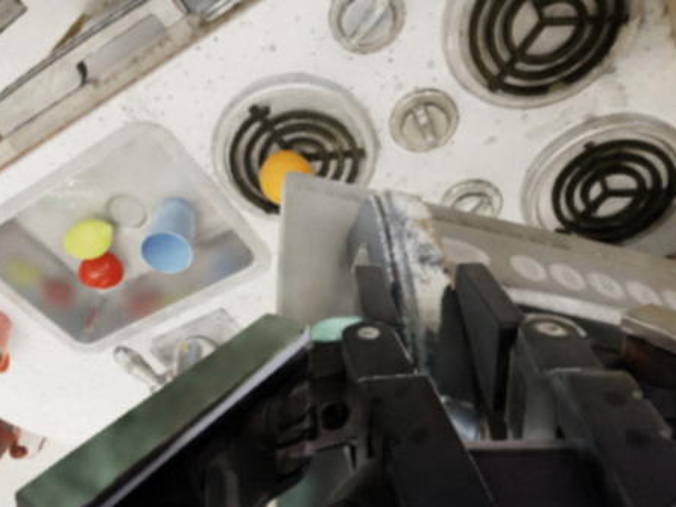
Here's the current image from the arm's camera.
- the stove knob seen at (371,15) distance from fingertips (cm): 30.8
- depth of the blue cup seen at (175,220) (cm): 58.6
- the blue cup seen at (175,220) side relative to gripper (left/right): left
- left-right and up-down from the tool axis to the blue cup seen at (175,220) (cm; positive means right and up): [-14.8, -11.4]
